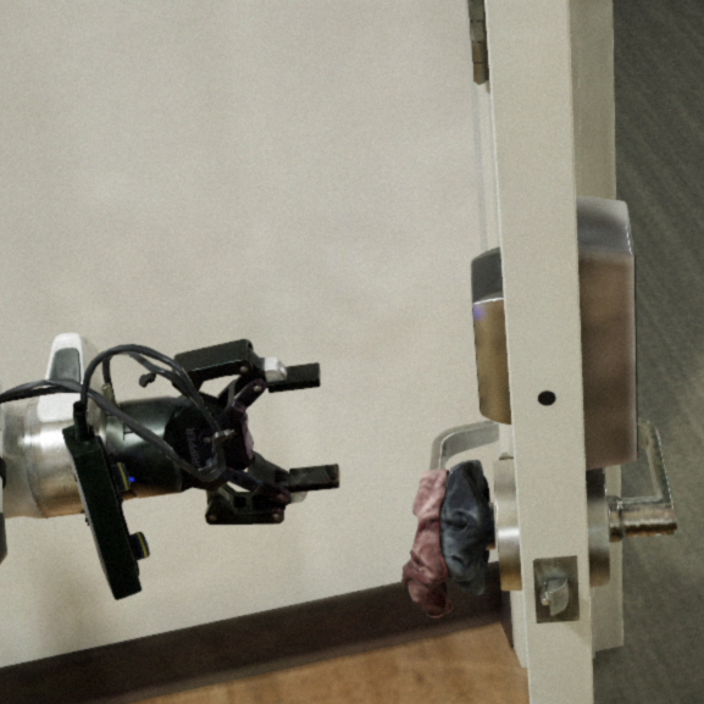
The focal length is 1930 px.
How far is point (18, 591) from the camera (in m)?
2.45
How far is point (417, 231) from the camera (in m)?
2.28
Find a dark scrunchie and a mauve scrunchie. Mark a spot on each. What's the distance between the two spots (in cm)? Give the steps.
Dark scrunchie: pixel (467, 481), depth ≈ 130.3 cm
Mauve scrunchie: pixel (427, 586), depth ≈ 131.8 cm
Difference across the image ≈ 7.7 cm
Depth difference = 131.8 - 130.3 = 1.5 cm
Straight-line distance = sqrt(difference across the image^2 + depth difference^2) = sqrt(7.7^2 + 1.5^2) = 7.8 cm
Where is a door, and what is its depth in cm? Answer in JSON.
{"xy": [574, 415], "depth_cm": 119.0}
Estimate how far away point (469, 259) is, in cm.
231.6
